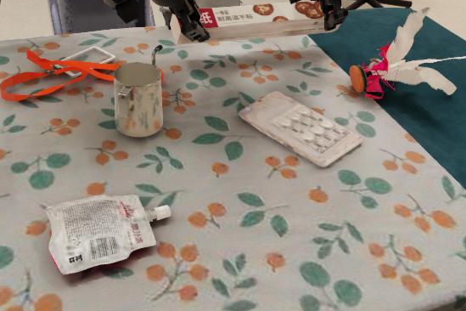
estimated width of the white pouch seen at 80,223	12.3cm
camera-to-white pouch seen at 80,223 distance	50.8cm
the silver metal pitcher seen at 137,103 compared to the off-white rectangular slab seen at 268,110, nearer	the silver metal pitcher
